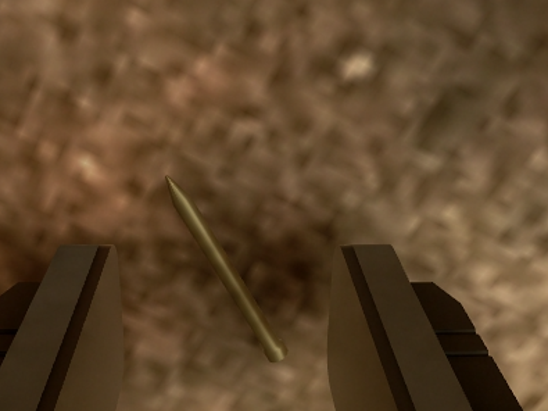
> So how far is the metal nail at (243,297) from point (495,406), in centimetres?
4.2
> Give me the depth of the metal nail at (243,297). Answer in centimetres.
10.5
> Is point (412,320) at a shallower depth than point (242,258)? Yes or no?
yes
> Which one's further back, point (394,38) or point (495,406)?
point (394,38)
